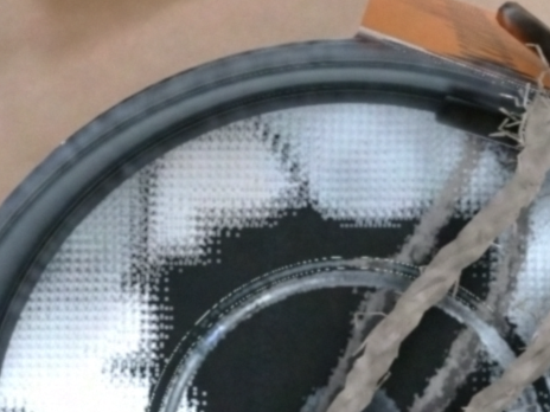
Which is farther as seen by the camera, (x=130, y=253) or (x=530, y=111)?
(x=130, y=253)

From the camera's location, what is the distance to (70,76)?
0.200m

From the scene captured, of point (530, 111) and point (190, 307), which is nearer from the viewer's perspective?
point (530, 111)

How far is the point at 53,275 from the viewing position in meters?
0.087

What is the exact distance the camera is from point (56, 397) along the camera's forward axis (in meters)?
0.088

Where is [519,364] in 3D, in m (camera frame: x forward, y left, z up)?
(0.074, -0.019, -0.013)

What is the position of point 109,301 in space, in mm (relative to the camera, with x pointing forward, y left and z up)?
(86, 15, -9)

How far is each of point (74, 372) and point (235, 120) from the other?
2.7 centimetres

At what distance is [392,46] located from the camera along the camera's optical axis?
2.92 inches

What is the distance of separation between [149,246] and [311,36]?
0.117 meters

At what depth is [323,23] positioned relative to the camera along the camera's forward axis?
0.194m

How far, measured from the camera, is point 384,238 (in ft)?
0.275

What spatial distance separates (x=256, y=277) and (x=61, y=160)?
20 mm

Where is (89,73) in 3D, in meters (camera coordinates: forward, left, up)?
(0.200, 0.039, 0.028)

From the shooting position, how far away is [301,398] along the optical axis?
8.6cm

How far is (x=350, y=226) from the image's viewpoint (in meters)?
0.084

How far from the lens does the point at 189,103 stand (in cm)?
7.8

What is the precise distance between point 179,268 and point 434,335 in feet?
0.078
